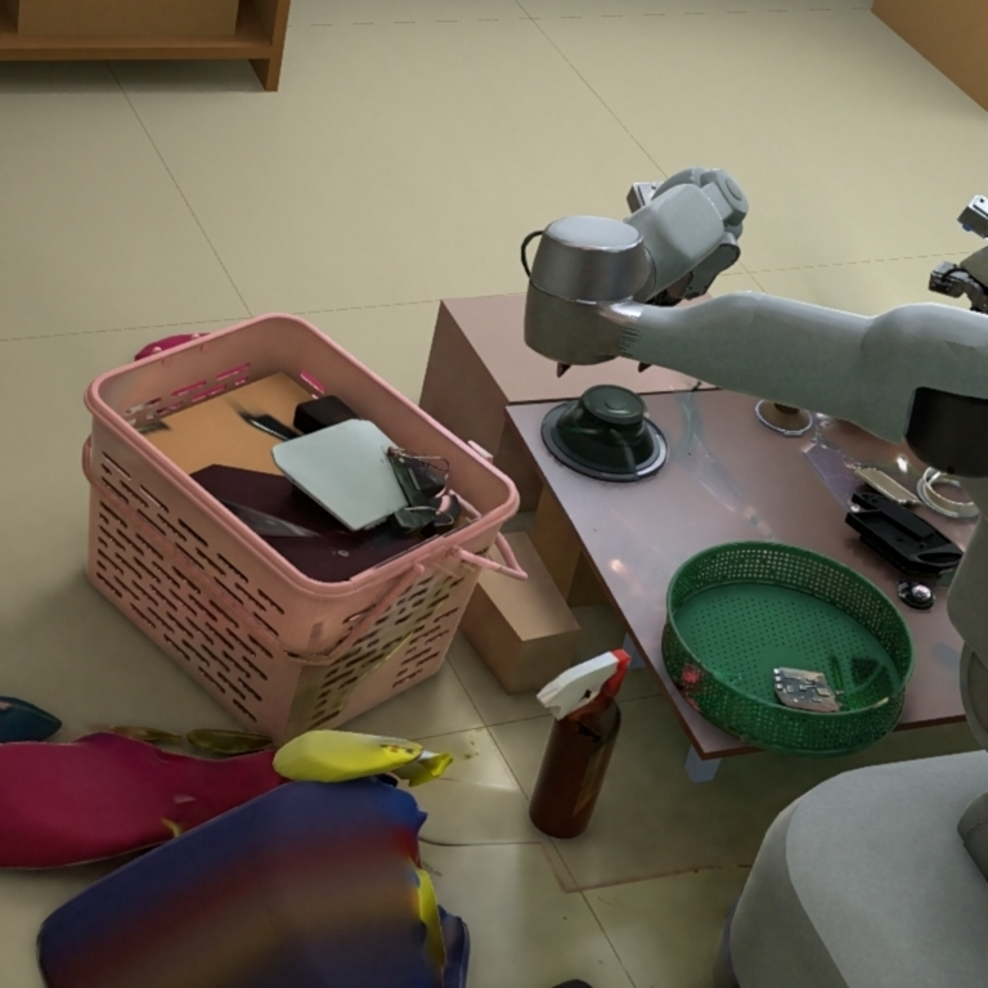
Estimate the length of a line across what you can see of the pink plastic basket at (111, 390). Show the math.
True span ≈ 48.3 cm
Edge pixels: (126, 365), (442, 660)
Apparent span = √((442 − 126)² + (660 − 365)²) = 432 px
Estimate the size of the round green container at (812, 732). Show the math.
True span ≈ 28.0 cm
Edge pixels: (666, 619), (909, 680)
Apparent span = √((909 − 666)² + (680 − 619)²) = 251 px
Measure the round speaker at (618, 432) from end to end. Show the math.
True span ≈ 11.7 cm
Edge pixels: (563, 464), (649, 416)
Apparent span = √((649 − 563)² + (464 − 416)²) = 98 px
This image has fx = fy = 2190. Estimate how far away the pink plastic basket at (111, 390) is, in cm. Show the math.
Distance = focal length × true span / apparent span = 2190 × 48.3 / 432 = 244.9 cm
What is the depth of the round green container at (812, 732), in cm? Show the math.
Distance = focal length × true span / apparent span = 2190 × 28.0 / 251 = 244.3 cm
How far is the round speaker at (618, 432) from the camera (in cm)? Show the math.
Distance = focal length × true span / apparent span = 2190 × 11.7 / 98 = 261.5 cm
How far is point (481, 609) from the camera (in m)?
2.52
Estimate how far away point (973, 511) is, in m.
2.63
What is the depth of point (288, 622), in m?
2.26
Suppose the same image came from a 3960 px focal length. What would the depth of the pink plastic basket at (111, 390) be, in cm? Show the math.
Distance = focal length × true span / apparent span = 3960 × 48.3 / 432 = 442.8 cm
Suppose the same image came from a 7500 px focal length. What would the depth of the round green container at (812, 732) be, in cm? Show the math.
Distance = focal length × true span / apparent span = 7500 × 28.0 / 251 = 836.7 cm
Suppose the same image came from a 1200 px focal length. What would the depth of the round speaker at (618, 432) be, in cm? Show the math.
Distance = focal length × true span / apparent span = 1200 × 11.7 / 98 = 143.3 cm
